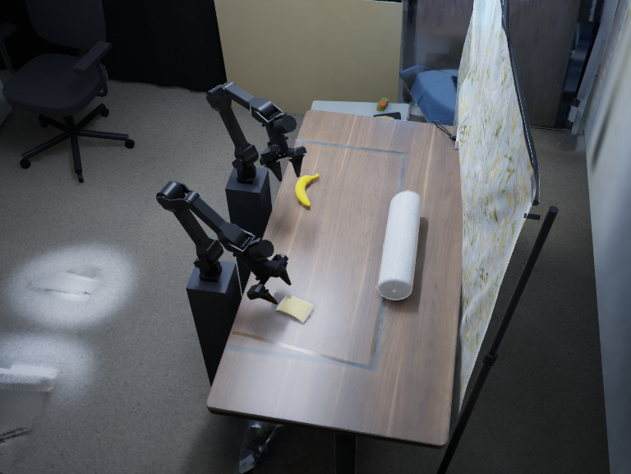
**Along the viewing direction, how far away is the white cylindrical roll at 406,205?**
approximately 2.61 m

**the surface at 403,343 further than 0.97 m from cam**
yes

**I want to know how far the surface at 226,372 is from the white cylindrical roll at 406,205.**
approximately 0.87 m

